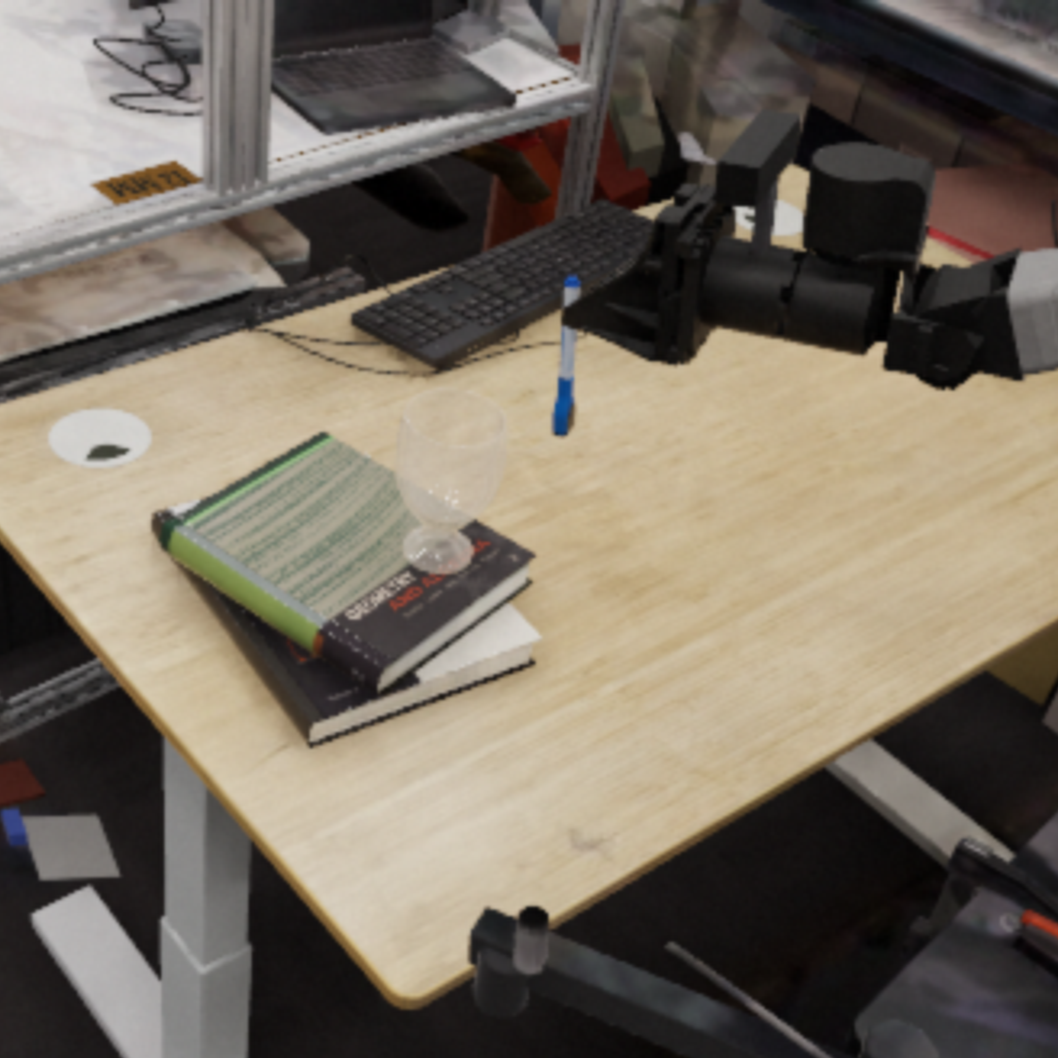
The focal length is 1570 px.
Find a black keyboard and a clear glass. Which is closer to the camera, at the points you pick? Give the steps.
Black keyboard: at (427, 327), depth ≈ 163.1 cm
Clear glass: at (462, 433), depth ≈ 125.2 cm
Depths: 125.2 < 163.1
Answer: clear glass
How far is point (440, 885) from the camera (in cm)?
111.1
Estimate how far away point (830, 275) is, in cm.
95.7
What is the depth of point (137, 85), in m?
2.077
